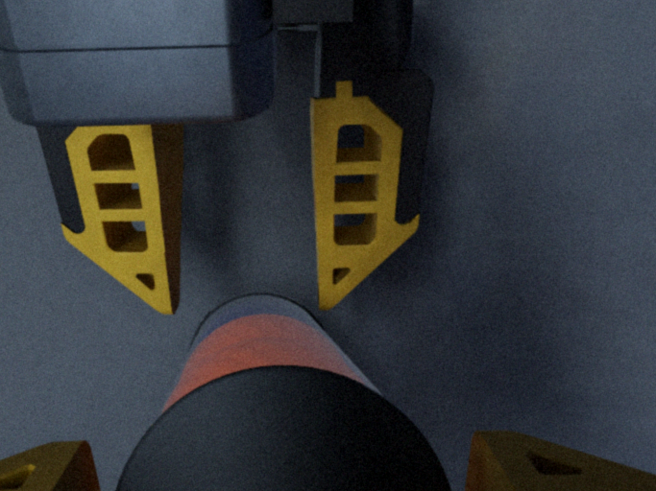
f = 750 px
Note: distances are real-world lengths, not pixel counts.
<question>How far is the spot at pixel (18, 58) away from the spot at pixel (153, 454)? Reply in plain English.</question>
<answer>Straight line: 5.8 centimetres.</answer>
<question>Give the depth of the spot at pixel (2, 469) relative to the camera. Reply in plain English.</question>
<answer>That's 8.1 centimetres.</answer>
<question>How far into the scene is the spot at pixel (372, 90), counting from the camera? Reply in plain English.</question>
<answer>Around 17.0 centimetres.</answer>
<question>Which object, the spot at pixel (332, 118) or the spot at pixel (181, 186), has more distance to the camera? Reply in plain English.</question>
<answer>Farther: the spot at pixel (181, 186)</answer>
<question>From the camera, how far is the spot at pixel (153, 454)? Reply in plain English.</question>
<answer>Roughly 8.6 centimetres from the viewpoint.</answer>
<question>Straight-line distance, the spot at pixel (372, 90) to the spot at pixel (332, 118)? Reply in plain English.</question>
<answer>Just about 1.1 centimetres.</answer>
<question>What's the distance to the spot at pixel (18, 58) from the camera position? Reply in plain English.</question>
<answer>I'd estimate 10.4 centimetres.</answer>
